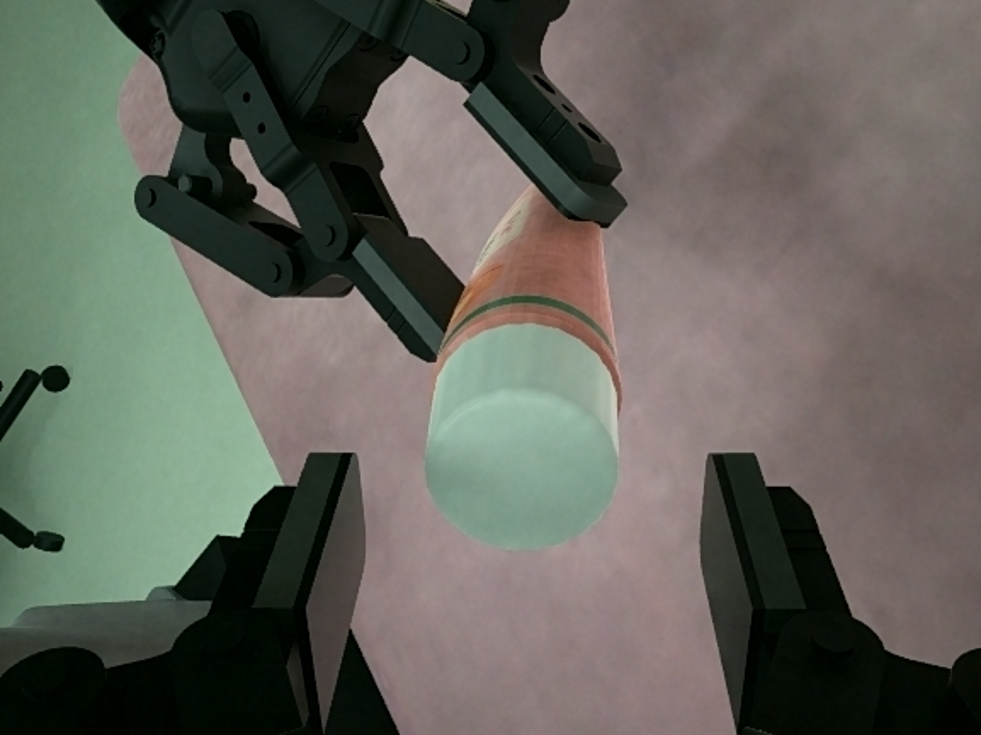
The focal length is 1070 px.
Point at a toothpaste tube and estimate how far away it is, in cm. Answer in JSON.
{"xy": [548, 262], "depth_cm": 20.4}
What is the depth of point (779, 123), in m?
0.38
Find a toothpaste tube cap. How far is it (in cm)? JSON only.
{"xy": [492, 434], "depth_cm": 16.7}
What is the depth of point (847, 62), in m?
0.37
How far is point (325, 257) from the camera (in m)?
0.25
